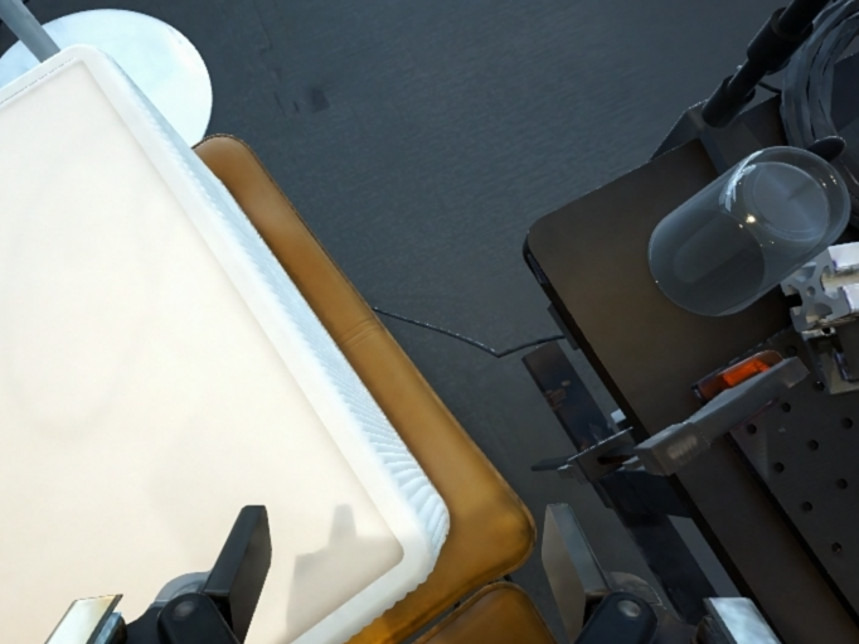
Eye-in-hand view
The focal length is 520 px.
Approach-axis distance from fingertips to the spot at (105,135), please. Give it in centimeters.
The spot at (105,135): 16.7 centimeters.
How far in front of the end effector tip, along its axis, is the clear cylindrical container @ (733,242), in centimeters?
12.6 centimeters along the approach axis.
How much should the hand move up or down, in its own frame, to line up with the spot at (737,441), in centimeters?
Move 4.4 centimeters down.
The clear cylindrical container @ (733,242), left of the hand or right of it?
Should be right.
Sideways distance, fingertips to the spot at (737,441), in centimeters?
Looks like 19.5 centimeters to the right.
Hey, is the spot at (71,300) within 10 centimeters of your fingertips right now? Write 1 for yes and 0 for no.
0
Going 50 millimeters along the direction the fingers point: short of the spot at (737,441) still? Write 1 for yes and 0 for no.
1
